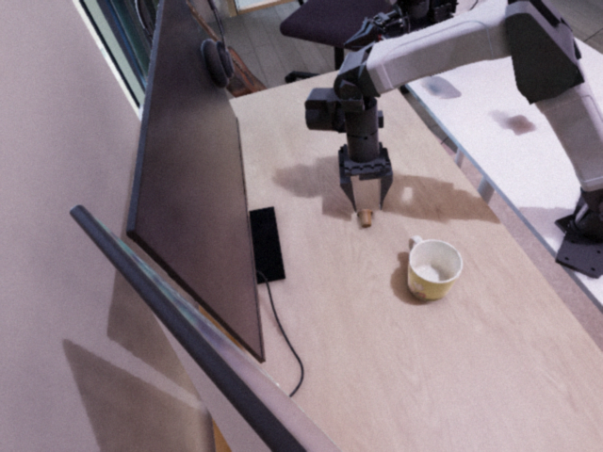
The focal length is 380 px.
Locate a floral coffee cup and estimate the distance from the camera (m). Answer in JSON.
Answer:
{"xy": [429, 282], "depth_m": 0.592}

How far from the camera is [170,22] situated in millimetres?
499

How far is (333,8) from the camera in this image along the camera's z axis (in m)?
1.858

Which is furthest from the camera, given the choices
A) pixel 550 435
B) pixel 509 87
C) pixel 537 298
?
pixel 509 87

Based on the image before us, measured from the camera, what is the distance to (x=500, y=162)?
0.818 metres

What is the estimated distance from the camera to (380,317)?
645 mm

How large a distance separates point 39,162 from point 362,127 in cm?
46.2

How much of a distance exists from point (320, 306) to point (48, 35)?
54.6 cm

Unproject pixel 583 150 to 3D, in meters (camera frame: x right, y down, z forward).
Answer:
(0.407, -0.109, 0.546)

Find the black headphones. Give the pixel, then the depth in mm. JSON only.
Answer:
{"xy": [218, 62], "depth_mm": 642}

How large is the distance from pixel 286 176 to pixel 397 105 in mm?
356

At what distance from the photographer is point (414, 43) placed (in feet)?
1.676

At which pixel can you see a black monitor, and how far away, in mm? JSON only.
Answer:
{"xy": [174, 149], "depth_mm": 387}

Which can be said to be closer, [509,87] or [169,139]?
[169,139]

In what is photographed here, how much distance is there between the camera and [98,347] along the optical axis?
36.1 cm

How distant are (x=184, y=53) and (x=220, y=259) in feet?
0.993

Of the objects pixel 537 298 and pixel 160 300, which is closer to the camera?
pixel 160 300

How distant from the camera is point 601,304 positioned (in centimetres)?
61.5

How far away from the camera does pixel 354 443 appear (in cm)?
54.0

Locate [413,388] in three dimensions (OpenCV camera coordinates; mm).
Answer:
(169, 246, 573)
